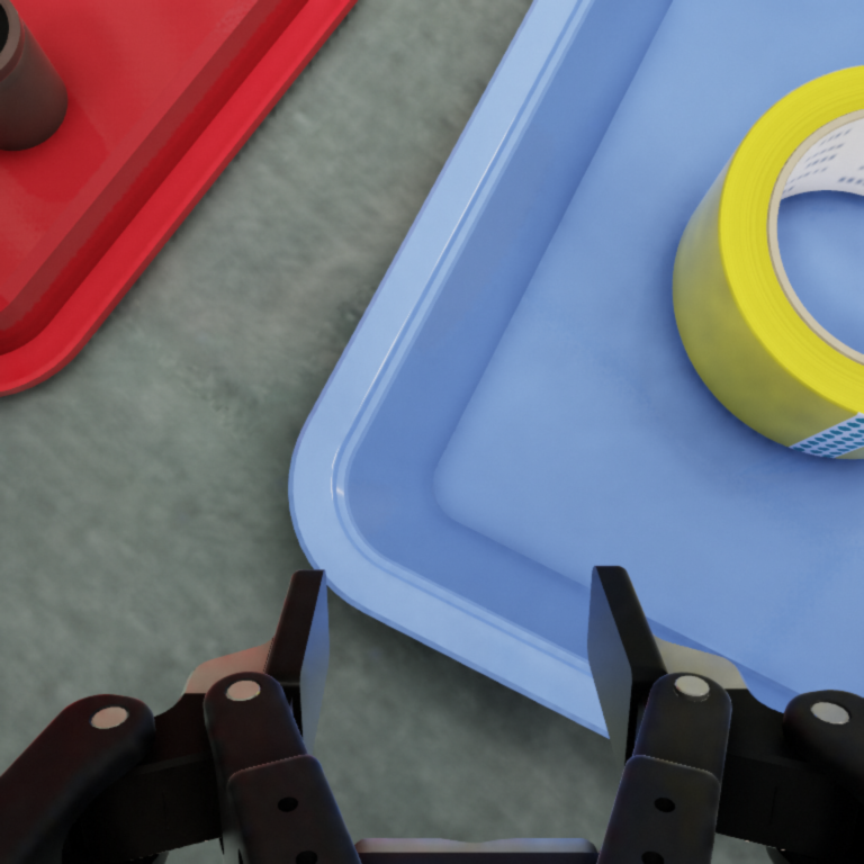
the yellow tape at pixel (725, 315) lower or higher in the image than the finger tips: higher
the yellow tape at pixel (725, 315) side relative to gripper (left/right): right
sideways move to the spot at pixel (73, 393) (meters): left: 0.123
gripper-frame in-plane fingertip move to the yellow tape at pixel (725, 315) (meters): right: 0.079, up: 0.038
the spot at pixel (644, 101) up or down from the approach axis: up
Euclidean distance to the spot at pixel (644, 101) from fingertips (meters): 0.214
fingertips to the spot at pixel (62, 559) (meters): 0.161
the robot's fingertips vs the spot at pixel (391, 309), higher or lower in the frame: lower
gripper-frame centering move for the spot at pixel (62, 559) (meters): left: 0.123, down: 0.042
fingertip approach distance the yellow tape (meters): 0.094
